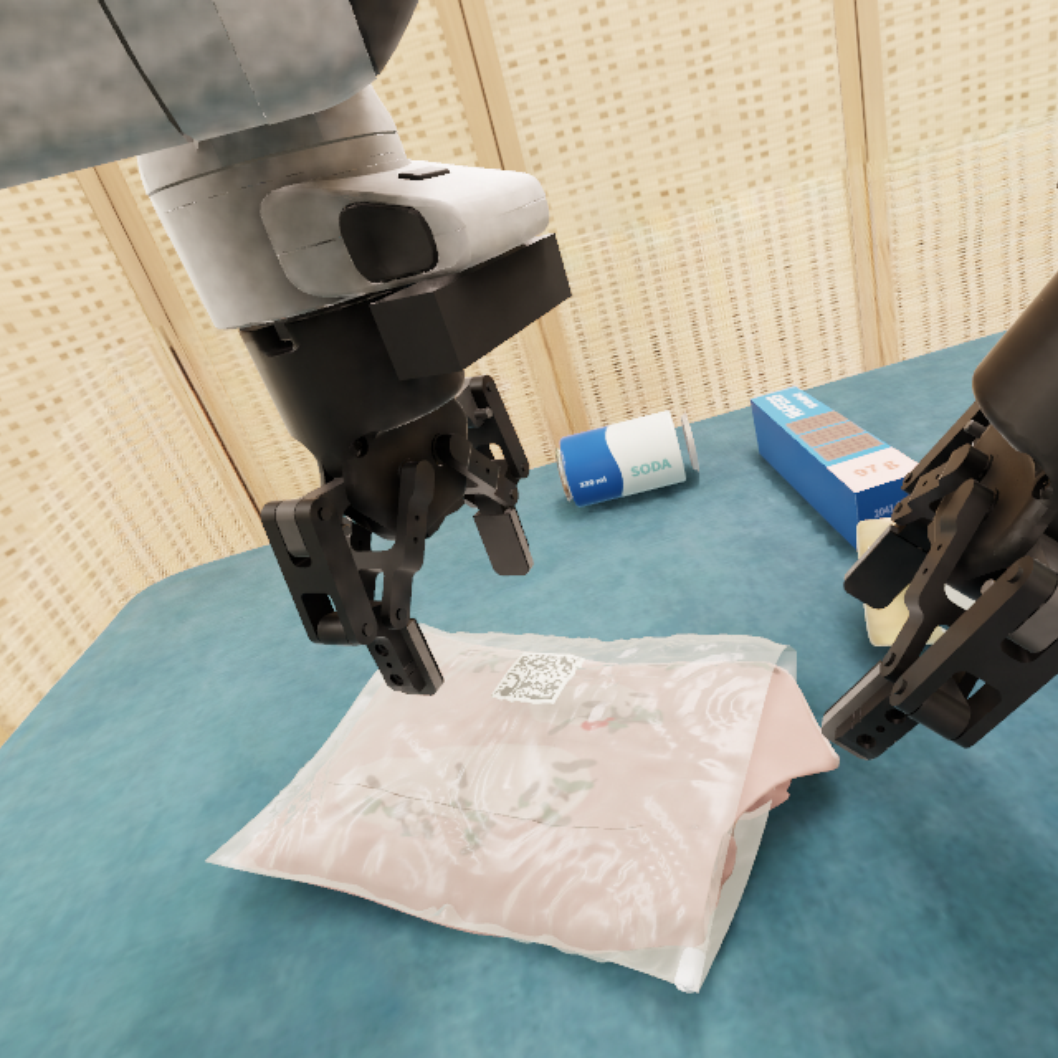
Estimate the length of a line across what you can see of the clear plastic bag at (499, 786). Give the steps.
Actual size ≈ 15.0 cm
Edges: (462, 927), (541, 634)
Size in the image = sqrt((541 - 462)^2 + (927 - 634)^2) = 303 px
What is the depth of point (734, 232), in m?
1.051
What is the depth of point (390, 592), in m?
0.291
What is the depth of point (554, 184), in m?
0.990
